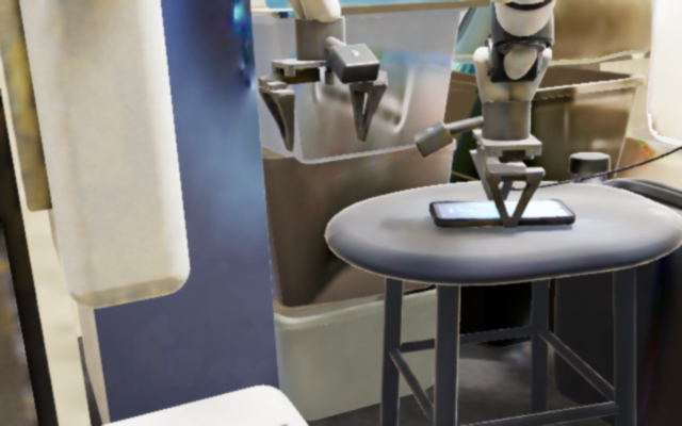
From the lens, the stool located at (409, 233) is about 91.7 centimeters away.
From the lens, pixel (532, 343) is about 118.8 centimeters away.
From the lens, the black smartphone located at (471, 213) is about 92.6 centimeters away.
From the lens, pixel (505, 175) is about 86.1 centimeters away.
From the lens, pixel (187, 375) is about 110.9 centimeters away.
From the lens, pixel (9, 195) is about 55.9 centimeters away.
The distance from the camera to pixel (653, 394) is 108.9 centimeters.
Pixel (35, 124) and pixel (143, 350) differ in depth, and the closer of them is pixel (35, 124).
